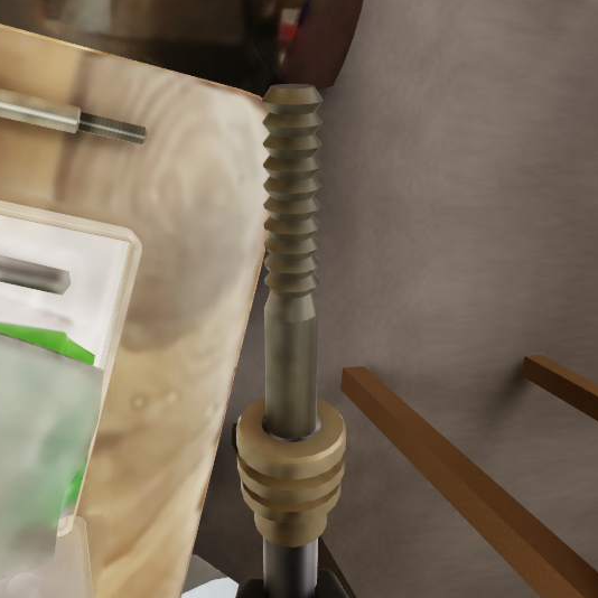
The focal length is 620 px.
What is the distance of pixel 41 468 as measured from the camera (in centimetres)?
17.2

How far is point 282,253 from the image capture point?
70 mm

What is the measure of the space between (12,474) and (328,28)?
0.761m

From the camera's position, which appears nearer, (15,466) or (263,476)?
(263,476)

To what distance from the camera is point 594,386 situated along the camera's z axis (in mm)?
1085

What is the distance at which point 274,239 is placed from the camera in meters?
0.071

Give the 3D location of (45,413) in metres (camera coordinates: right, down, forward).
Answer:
(-0.070, 0.031, 0.169)

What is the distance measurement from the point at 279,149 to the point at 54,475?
14.3 cm

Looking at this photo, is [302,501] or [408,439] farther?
[408,439]

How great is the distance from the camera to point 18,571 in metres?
0.181

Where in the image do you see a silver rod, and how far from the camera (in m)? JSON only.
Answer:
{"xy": [270, 461], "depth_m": 0.078}

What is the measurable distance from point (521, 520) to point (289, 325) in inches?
28.01

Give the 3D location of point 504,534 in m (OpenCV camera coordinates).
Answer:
(0.220, 0.252, 0.697)

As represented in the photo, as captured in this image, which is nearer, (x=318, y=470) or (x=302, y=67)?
(x=318, y=470)

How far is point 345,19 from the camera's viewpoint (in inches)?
31.99

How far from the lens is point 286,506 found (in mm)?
82

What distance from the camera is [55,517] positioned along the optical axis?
0.581 ft

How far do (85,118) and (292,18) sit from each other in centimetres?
67.7
